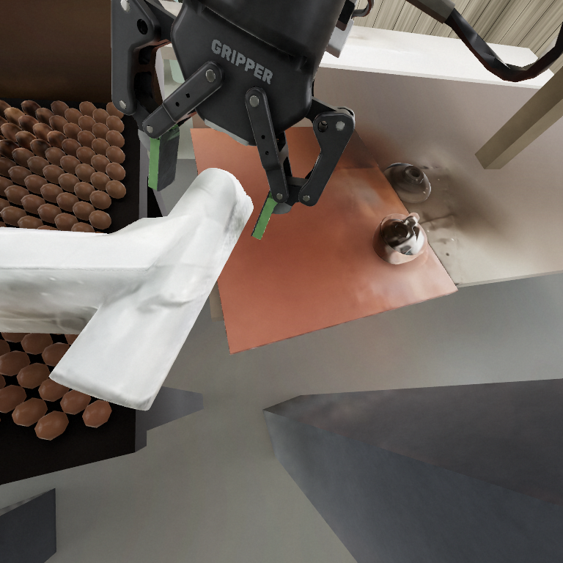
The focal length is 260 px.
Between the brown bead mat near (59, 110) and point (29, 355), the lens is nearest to point (29, 355).
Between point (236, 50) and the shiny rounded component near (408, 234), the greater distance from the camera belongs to the shiny rounded component near (408, 234).
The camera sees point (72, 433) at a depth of 19.3 cm.
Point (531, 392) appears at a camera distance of 17.7 cm.
